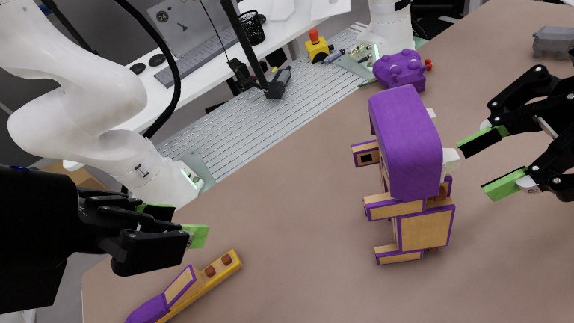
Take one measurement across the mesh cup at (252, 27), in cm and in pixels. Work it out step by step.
True span ≈ 13.0 cm
Opposite edges: (247, 11), (258, 44)
Apparent span = √((258 - 247)² + (44 - 11)²) = 35 px
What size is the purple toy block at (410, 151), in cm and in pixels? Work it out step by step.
True span ≈ 11.8 cm
Opposite edges: (391, 88), (424, 197)
Apparent span = √((424 - 391)² + (197 - 88)²) = 114 px
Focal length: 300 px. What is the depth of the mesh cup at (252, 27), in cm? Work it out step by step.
Distance from the camera = focal length · true span / apparent span = 300 · 13.0 / 35 = 111.4 cm
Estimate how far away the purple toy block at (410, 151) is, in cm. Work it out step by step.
Distance from the camera = focal length · true span / apparent span = 300 · 11.8 / 114 = 31.1 cm
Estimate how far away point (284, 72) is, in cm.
106.8
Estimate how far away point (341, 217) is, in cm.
51.0
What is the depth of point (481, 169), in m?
0.492
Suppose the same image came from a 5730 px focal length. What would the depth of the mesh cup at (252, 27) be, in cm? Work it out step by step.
Distance from the camera = focal length · true span / apparent span = 5730 · 13.0 / 35 = 2128.3 cm
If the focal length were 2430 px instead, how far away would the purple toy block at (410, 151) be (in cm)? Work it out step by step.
Distance from the camera = focal length · true span / apparent span = 2430 · 11.8 / 114 = 251.5 cm
